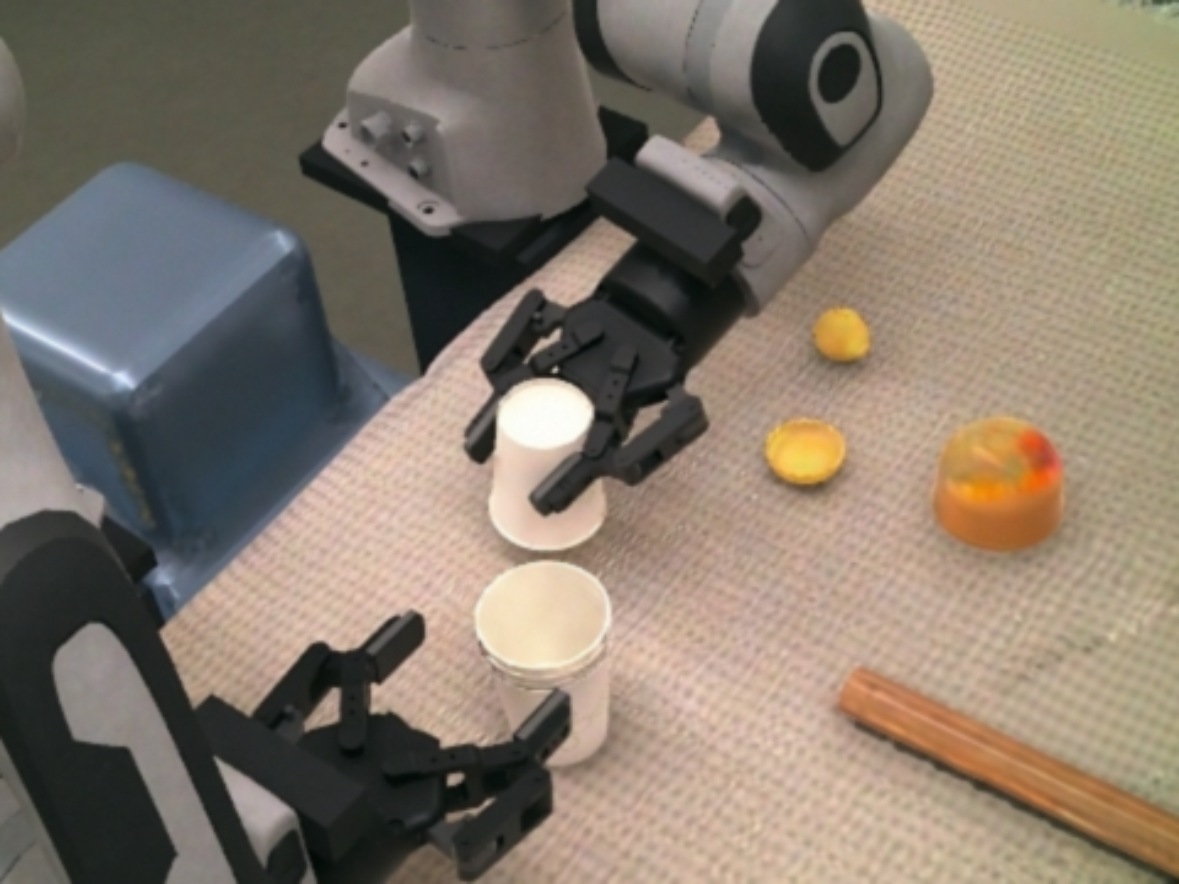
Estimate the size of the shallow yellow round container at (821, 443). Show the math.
True size ≈ 4.7 cm
Edge pixels: (766, 450), (844, 450)
Size in the image = 844 - 766 = 78 px
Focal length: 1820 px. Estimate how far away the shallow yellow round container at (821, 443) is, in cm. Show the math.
Depth = focal length * true size / size in the image = 1820 * 4.7 / 78 = 109.7 cm
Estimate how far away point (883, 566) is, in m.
1.056
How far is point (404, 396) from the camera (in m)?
1.213
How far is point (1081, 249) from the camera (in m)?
1.218
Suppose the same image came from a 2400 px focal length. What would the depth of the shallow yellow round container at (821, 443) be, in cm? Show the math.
Depth = focal length * true size / size in the image = 2400 * 4.7 / 78 = 144.6 cm
